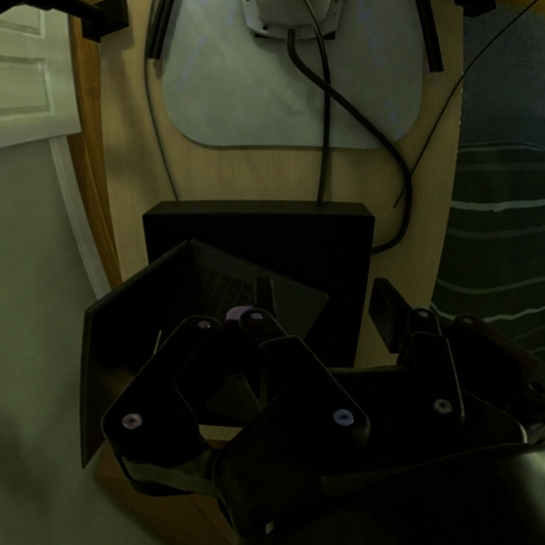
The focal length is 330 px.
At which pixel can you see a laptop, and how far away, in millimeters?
[130,338], 411 millimeters

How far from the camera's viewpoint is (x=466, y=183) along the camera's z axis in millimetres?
1096

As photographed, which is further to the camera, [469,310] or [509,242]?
[469,310]

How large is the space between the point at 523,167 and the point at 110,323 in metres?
1.460

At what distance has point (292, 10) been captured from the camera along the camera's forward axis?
35.5cm

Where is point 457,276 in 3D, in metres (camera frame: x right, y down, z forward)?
(0.760, 0.018, 1.228)

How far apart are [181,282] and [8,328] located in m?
0.943

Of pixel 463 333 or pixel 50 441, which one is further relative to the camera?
pixel 50 441

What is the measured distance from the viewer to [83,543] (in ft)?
3.148

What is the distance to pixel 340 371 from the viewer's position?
0.095 metres

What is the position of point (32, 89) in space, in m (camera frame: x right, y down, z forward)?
(-0.939, -0.699, 0.921)

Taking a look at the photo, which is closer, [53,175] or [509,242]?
[509,242]

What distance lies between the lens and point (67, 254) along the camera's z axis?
1.362 meters

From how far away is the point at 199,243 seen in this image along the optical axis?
48.4 cm

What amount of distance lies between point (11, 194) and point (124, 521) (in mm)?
1654

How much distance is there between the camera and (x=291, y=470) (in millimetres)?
62

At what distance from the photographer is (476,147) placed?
3.671 feet

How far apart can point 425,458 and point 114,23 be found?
2.063 ft
